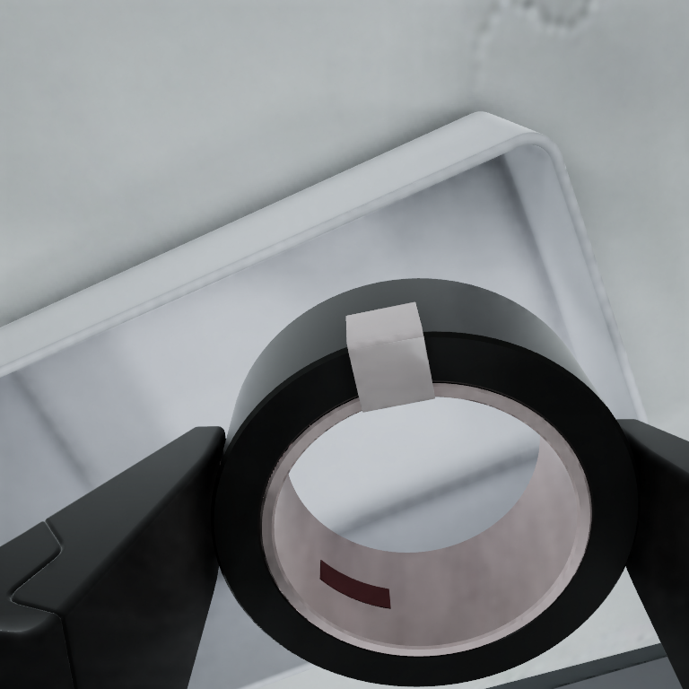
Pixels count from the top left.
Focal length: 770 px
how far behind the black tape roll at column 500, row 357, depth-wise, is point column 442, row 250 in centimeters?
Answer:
around 12.5 cm
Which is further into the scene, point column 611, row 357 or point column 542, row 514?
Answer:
point column 611, row 357
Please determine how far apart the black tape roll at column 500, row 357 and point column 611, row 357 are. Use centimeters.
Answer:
around 10.0 cm
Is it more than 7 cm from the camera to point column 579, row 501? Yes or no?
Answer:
yes
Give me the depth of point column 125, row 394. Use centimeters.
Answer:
around 22.5 cm
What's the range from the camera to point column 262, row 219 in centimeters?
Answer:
around 19.0 cm
